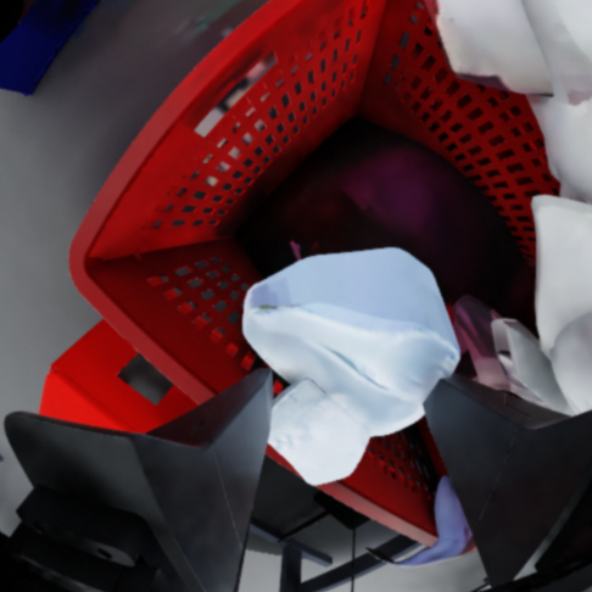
Operator: Which lies at a shorter distance from the camera: the crumpled fabric scrap @ 307,314 or the red plastic basket @ 327,197?
Robot: the crumpled fabric scrap
Operator: How far into the scene is point 464,472, counting from the camera (inches)?
Robot: around 3 inches
Operator: Check which of point 439,257 and point 145,18 is farther from the camera.
Robot: point 145,18
Operator: Range to point 40,77 (inches)?
Robot: around 28 inches
Operator: distance camera point 262,110
Use inches.
Robot: around 13 inches
